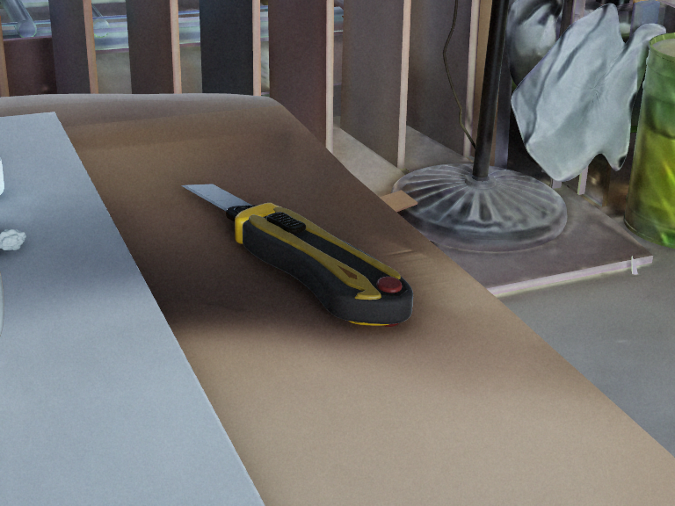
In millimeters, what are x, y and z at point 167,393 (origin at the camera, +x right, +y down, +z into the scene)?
(-74, 61, 498)

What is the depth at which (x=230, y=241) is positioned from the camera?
68.3cm

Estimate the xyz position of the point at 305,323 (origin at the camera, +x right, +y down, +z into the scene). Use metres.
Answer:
(-0.017, 0.037, 0.594)

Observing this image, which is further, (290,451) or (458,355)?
(458,355)

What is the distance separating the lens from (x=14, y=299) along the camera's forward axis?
1.877 feet

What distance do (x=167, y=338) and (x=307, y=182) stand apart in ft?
0.832

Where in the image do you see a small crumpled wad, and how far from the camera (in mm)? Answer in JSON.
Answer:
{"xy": [7, 242], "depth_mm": 615}

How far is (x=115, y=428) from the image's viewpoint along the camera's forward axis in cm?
47.3

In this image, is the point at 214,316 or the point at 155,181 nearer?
the point at 214,316

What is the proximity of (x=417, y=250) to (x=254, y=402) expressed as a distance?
0.188 metres

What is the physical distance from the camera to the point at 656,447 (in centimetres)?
50.1

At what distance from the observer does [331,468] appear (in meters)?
0.481

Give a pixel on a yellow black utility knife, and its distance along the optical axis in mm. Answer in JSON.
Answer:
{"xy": [376, 300], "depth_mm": 583}

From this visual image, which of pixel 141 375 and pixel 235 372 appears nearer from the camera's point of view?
pixel 141 375

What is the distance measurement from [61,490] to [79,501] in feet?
0.034

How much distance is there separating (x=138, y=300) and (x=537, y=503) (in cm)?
22.5

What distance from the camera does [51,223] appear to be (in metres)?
0.656

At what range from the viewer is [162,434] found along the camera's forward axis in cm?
46.9

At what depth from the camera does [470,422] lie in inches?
20.28
